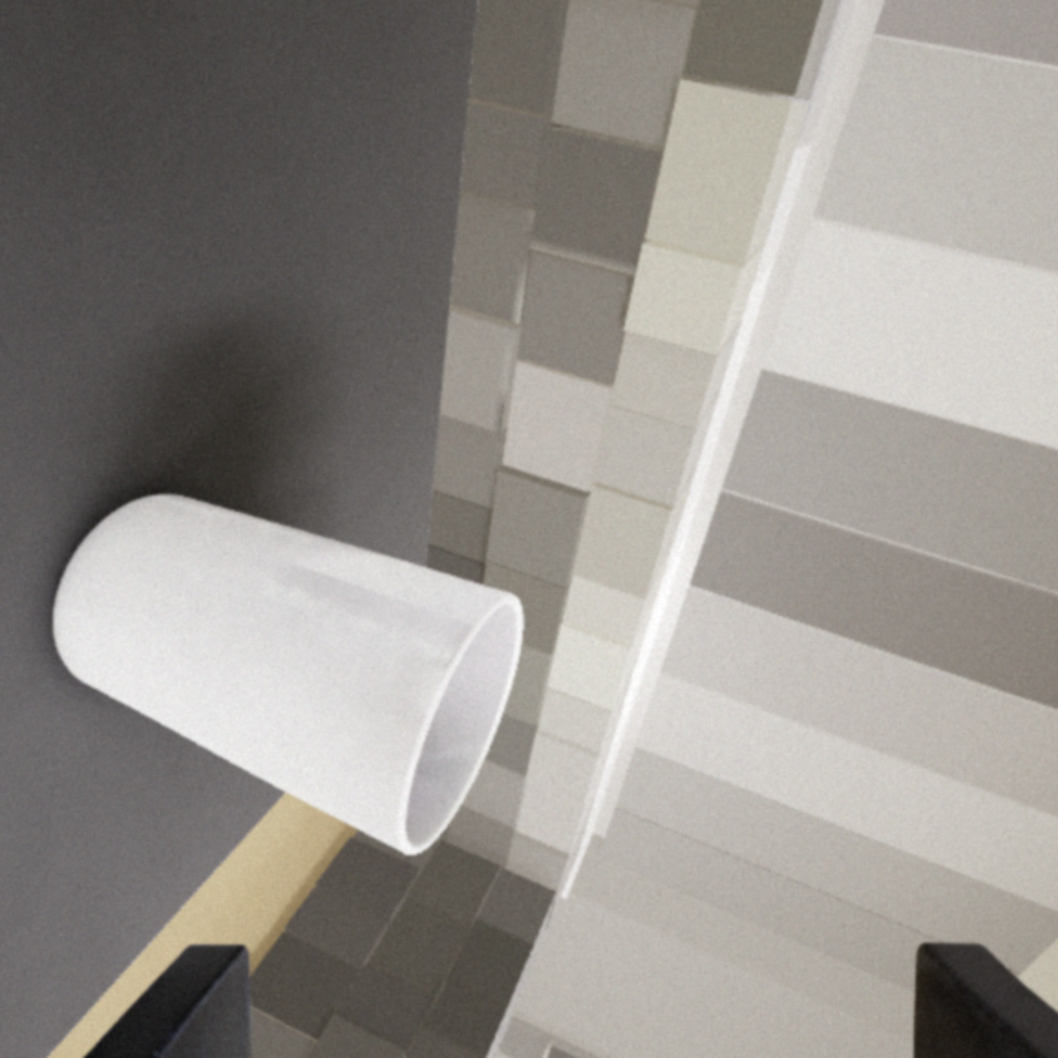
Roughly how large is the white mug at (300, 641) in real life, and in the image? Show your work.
Actual size ≈ 14.4 cm
Edges: (89, 532), (491, 740)
Size in the image = sqrt((491 - 89)^2 + (740 - 532)^2) = 453 px
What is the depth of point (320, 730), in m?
0.198
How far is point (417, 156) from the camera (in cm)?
32.7
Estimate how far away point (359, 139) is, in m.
0.286
